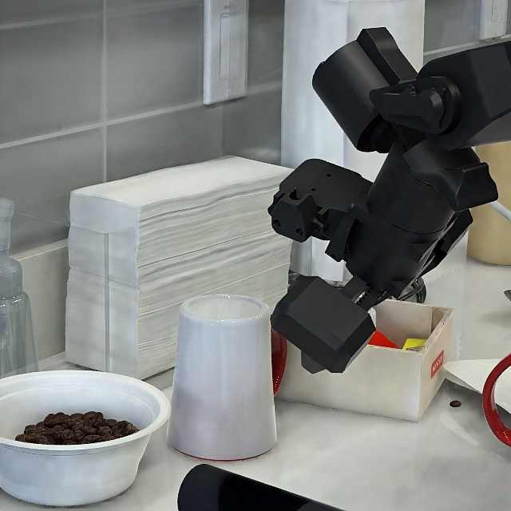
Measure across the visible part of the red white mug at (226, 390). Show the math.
Physical span ≈ 13.5 cm
Edges: (220, 461), (236, 294)
Span in pixels = √((236 − 220)² + (461 − 294)²) = 168 px
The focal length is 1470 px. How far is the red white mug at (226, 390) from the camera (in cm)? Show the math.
Distance = focal length × physical span / span in pixels = 1470 × 13.5 / 168 = 118.1 cm
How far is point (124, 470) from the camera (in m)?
1.068
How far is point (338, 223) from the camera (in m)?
1.004
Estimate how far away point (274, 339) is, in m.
1.229
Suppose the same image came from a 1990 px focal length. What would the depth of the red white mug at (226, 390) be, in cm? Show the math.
Distance = focal length × physical span / span in pixels = 1990 × 13.5 / 168 = 159.9 cm
